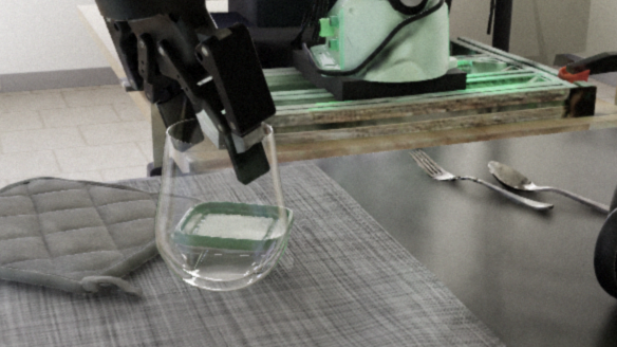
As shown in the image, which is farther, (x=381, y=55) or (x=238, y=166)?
(x=381, y=55)

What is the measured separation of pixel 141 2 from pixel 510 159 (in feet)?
2.016

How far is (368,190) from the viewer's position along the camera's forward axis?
98.7 centimetres

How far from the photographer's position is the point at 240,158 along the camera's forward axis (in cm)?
61.2

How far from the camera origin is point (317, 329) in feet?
2.291

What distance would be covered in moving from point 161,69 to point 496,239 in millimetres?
367

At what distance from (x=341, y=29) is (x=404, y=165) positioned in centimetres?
25.7

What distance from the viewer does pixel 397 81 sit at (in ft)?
4.041

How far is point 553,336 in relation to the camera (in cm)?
68.9

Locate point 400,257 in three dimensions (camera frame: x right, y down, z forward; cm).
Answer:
(7.7, 7.0, 82.2)

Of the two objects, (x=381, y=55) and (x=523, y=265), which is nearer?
(x=523, y=265)

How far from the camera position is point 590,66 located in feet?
4.372

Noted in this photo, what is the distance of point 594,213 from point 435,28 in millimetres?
411

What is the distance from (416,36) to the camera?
1.231 metres

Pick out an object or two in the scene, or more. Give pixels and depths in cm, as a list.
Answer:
- silver spoon (515,183): 100.2 cm
- silver fork (431,172): 102.8 cm
- grey quilted pot holder (38,249): 81.6 cm

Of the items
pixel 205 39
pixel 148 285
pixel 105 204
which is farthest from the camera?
pixel 105 204

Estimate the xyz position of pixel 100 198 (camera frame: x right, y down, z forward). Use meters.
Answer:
(-0.194, 0.023, 0.935)

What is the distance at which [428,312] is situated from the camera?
711 mm
